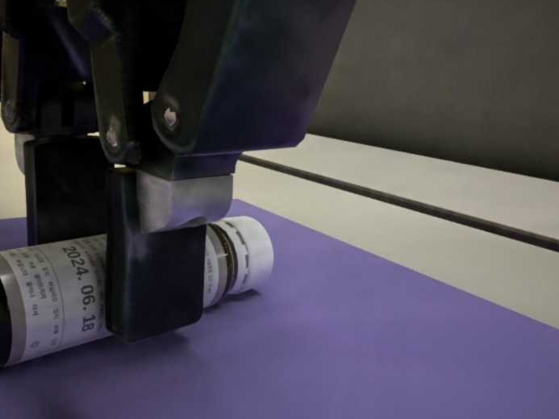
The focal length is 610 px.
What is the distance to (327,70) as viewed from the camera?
10.9cm

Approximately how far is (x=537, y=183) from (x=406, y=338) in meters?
0.304

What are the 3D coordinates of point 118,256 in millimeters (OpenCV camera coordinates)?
(-33, 10, 126)

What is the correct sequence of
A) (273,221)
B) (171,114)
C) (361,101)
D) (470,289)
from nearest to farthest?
(171,114) < (470,289) < (273,221) < (361,101)

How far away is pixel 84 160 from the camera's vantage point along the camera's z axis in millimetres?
158

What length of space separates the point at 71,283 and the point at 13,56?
0.056 m

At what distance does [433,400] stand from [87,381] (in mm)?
71

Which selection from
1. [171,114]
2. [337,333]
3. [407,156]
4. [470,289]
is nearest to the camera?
[171,114]

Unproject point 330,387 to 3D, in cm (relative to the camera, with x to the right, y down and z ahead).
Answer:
(1.1, 3.7, 12.7)

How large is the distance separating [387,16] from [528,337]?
18.85 inches

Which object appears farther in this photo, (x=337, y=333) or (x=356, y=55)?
(x=356, y=55)

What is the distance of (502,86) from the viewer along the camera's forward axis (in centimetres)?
48.7

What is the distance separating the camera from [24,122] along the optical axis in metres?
0.146

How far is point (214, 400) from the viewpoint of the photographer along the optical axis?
120 millimetres

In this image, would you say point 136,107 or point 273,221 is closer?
point 136,107

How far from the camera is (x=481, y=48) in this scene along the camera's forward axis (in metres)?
0.500

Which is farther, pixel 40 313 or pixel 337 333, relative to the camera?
pixel 337 333

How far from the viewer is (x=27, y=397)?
11.8 centimetres

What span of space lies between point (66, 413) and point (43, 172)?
0.063m

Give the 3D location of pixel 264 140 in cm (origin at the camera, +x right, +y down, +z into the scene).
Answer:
(-0.3, -1.2, 10.9)

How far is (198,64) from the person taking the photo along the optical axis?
9.5cm

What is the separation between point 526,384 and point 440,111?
0.437 m

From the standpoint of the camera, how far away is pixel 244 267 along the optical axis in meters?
0.165
